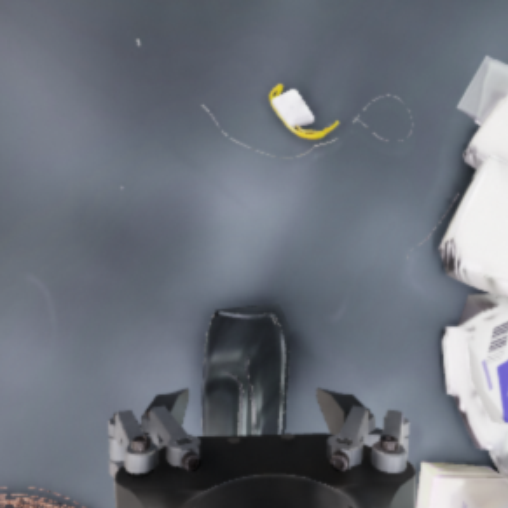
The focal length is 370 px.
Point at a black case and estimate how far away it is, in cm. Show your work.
Pixel: (241, 395)
Edge pixels: (202, 370), (288, 370)
Apparent size = 288 - 202 = 86 px
Actual size ~ 5.6 cm
Depth = focal length * actual size / apparent size = 370 * 5.6 / 86 = 24.1 cm
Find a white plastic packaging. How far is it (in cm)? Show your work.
Pixel: (470, 414)
Edge pixels: (445, 328), (500, 450)
Apparent size = sqrt((500 - 445)**2 + (450 - 328)**2) = 134 px
Actual size ~ 9.9 cm
Depth = focal length * actual size / apparent size = 370 * 9.9 / 134 = 27.3 cm
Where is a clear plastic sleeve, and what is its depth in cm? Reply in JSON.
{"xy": [487, 98], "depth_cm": 23.7}
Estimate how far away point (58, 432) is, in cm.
27.1
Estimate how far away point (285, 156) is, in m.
0.243
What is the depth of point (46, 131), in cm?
23.9
